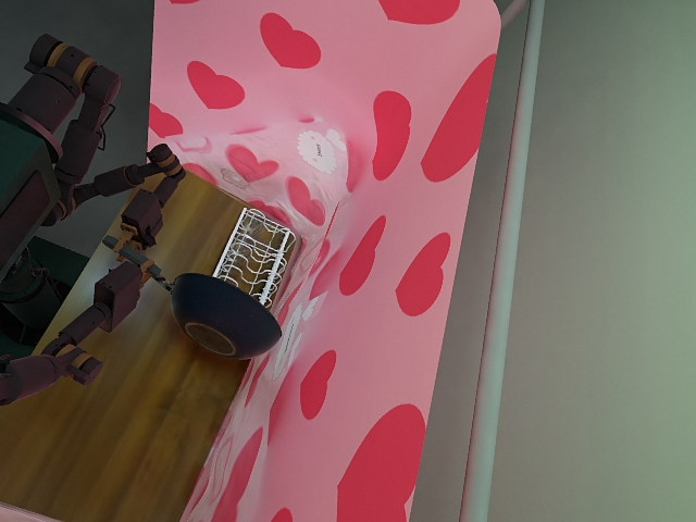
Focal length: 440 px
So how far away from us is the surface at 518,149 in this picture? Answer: 59.5 centimeters
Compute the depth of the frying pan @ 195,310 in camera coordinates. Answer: 101.7 centimeters
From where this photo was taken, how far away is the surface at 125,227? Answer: 106.0 centimeters
